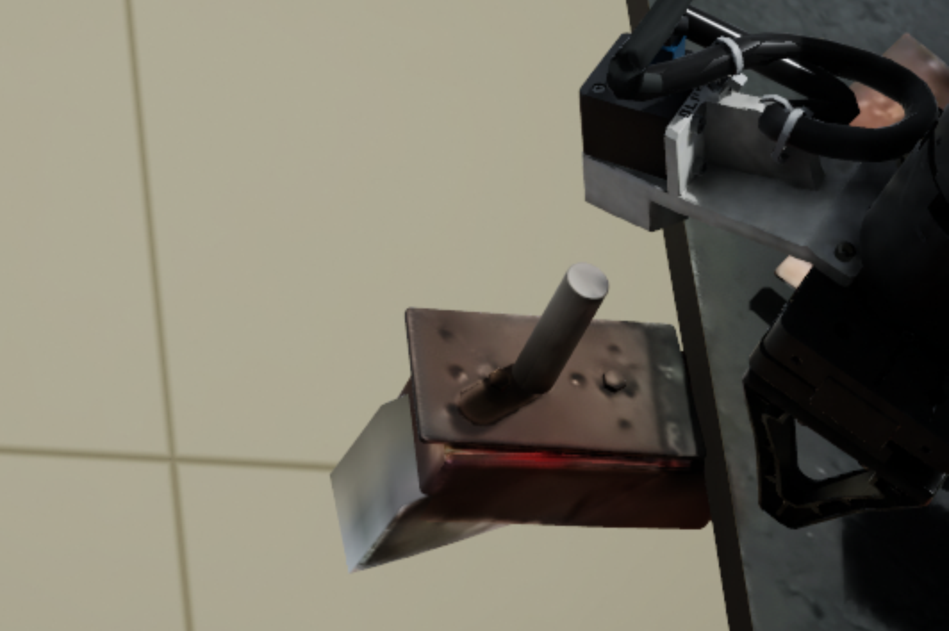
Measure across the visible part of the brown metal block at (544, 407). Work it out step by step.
Real size: about 11.0 cm
Edges: (362, 431), (691, 389)
Size in the image = sqrt((691 - 362)^2 + (431 - 389)^2) = 332 px
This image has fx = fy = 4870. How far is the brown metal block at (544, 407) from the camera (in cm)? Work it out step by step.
Depth = focal length * real size / size in the image = 4870 * 11.0 / 332 = 161.4 cm
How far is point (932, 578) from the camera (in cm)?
157.5
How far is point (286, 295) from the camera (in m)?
2.610
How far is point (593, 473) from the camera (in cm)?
159.4
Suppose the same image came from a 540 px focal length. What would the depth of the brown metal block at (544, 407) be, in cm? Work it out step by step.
Depth = focal length * real size / size in the image = 540 * 11.0 / 332 = 17.9 cm
